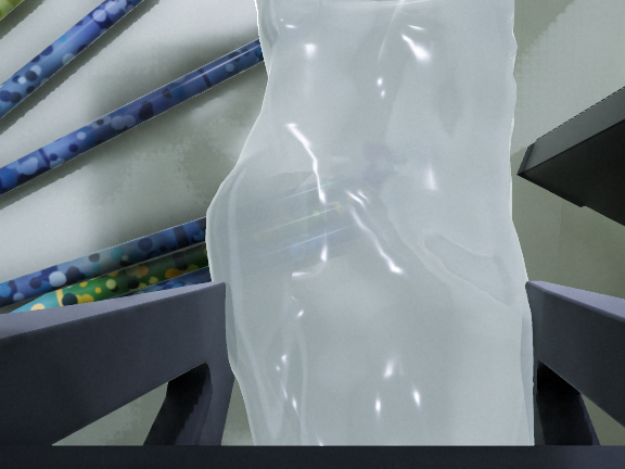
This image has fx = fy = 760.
### How distant is the blue pencil at pixel column 142, row 249 from the gripper fingertips? Tell me briefly.
About 0.16 metres.

